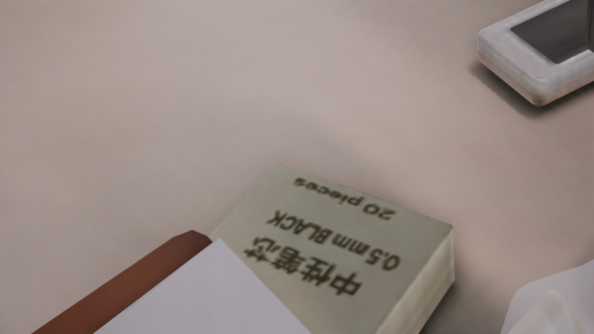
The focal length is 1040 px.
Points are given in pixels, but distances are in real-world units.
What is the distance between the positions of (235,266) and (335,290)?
0.262 ft

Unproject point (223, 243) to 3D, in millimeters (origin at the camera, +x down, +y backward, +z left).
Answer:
(21, -285, 20)

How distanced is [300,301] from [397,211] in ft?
0.175

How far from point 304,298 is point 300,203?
47 mm

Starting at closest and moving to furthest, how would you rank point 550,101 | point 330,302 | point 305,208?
point 330,302 → point 305,208 → point 550,101

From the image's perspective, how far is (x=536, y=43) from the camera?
0.457m

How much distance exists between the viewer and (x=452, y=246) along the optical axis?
0.375 m

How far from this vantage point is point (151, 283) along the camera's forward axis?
0.942 feet

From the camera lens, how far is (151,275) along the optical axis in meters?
0.289

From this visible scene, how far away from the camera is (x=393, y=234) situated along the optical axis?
36.8cm

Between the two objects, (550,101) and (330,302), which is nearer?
(330,302)

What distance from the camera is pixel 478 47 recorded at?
0.471 metres

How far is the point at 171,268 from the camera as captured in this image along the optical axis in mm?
288

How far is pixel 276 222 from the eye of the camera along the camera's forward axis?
0.379m

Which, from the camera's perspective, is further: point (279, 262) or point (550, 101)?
point (550, 101)

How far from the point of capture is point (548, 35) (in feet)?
1.511

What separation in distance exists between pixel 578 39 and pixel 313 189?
15.0cm

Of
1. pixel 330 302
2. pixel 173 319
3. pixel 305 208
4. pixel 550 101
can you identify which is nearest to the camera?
pixel 173 319

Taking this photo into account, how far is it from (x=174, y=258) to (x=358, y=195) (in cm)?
11.2

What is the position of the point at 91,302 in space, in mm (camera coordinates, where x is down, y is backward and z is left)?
(38, -288, 57)

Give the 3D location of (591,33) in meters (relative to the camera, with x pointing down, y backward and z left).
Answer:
(-0.040, -0.308, -0.088)

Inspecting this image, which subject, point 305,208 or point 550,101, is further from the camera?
point 550,101
